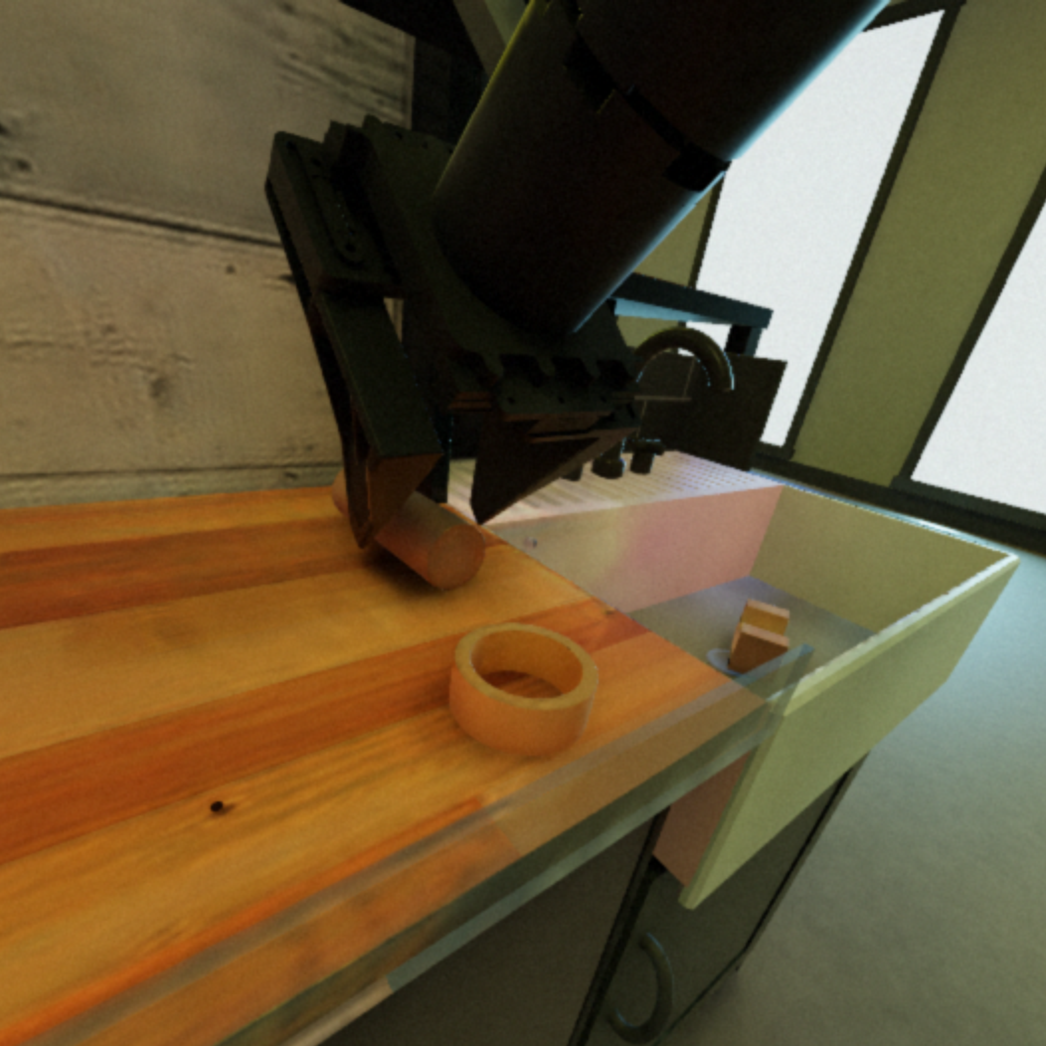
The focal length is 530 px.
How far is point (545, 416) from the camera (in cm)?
15.4
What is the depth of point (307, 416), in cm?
29.1
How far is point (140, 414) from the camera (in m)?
0.247
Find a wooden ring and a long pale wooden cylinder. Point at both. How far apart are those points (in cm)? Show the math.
Wooden ring: at (523, 724), depth: about 13.3 cm
Long pale wooden cylinder: at (430, 553), depth: about 19.9 cm
Difference across the image: about 5.4 cm
Depth difference = 19.9 - 13.3 = 6.6 cm
Total distance = sqrt(difference across the image^2 + depth difference^2) = sqrt(5.4^2 + 6.6^2) = 8.5 cm
